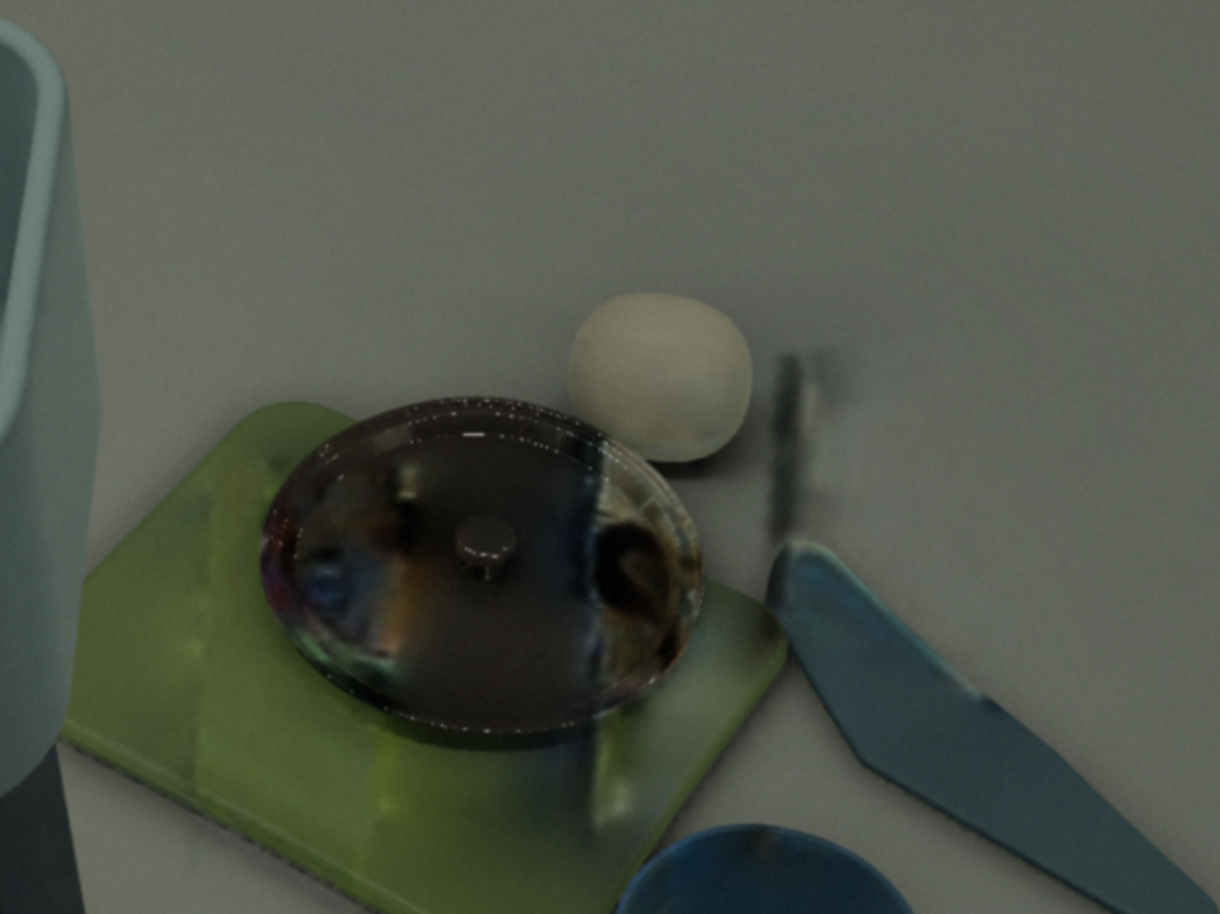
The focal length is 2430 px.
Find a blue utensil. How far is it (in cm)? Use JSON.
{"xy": [826, 612], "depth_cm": 53.3}
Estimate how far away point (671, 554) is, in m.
0.54
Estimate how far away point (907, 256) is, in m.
0.62
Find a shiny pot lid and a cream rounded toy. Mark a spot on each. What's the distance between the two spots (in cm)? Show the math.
Shiny pot lid: pixel (449, 505), depth: about 54.7 cm
Cream rounded toy: pixel (693, 366), depth: about 54.3 cm
Offset in the image plane: about 6.3 cm
Depth offset = 54.7 - 54.3 = 0.4 cm
Distance = sqrt(offset in the image plane^2 + depth offset^2) = sqrt(6.3^2 + 0.4^2) = 6.3 cm
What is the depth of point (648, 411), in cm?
55.1
